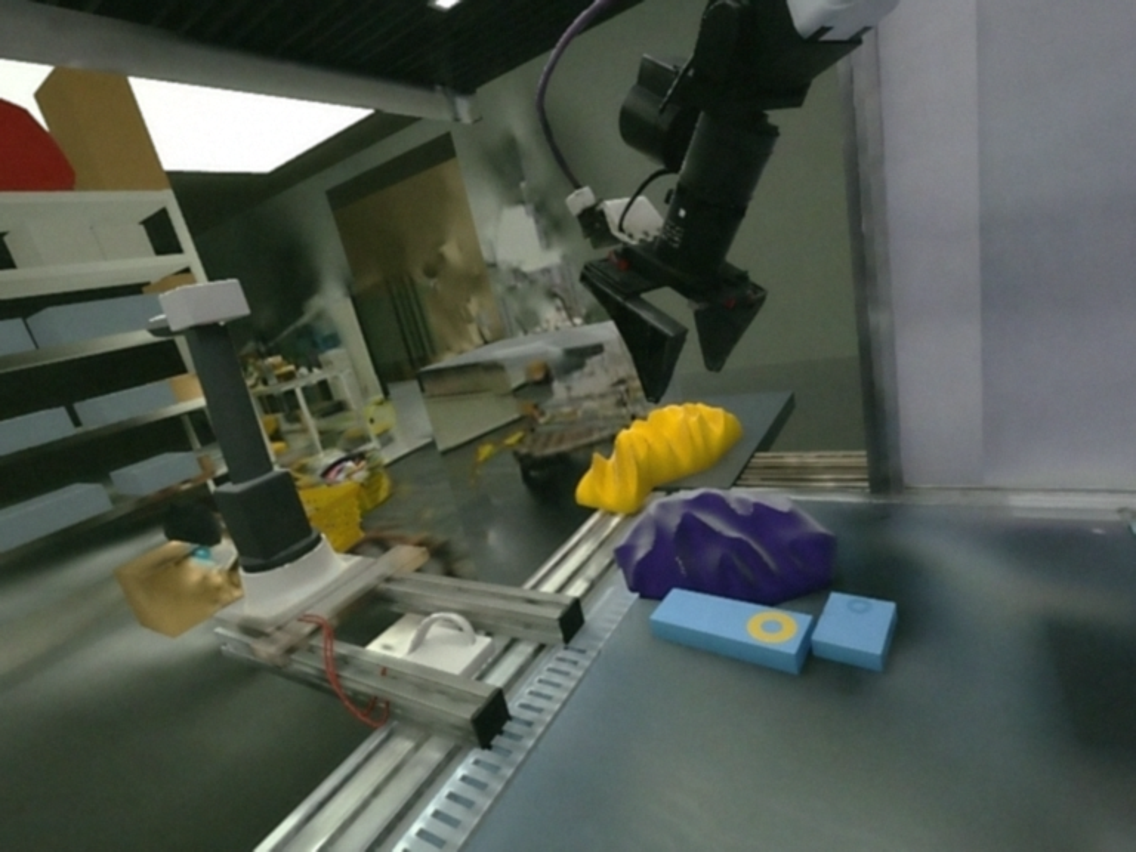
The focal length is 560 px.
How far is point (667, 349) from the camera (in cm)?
41.5
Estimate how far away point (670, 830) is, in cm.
28.7
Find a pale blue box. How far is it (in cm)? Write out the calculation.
Location: (724, 630)
Opposite edges: (724, 655), (738, 601)
Span in the image = √((738 − 724)² + (655 − 601)²) = 56 px
Actual span ≈ 4.3 cm
Distance = focal length × actual span / span in the image = 560 × 4.3 / 56 = 43.0 cm
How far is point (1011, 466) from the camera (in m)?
0.519
